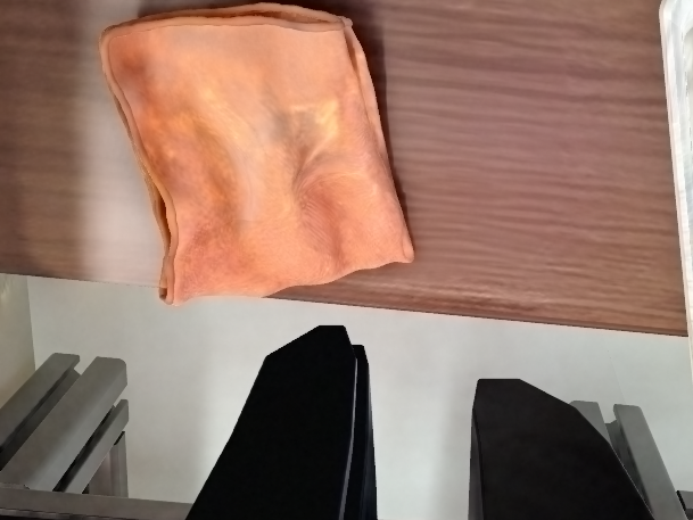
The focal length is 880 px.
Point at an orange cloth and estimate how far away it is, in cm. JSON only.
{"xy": [271, 155], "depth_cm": 30.8}
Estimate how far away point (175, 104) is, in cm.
31.5
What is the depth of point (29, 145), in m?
0.34
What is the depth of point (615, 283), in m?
0.36
